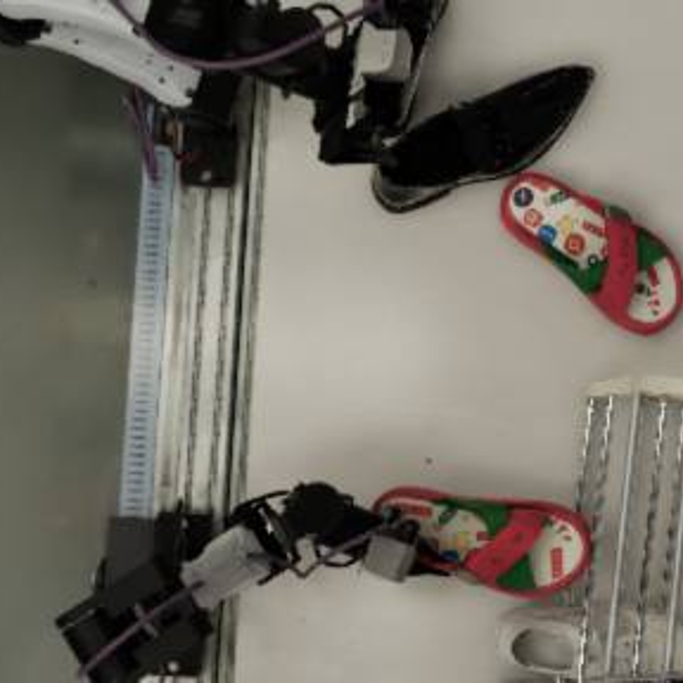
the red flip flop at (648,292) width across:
0.11 m.
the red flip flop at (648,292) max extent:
0.26 m.
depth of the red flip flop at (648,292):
1.61 m.
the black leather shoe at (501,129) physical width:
0.10 m.
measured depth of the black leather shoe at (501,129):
1.59 m.
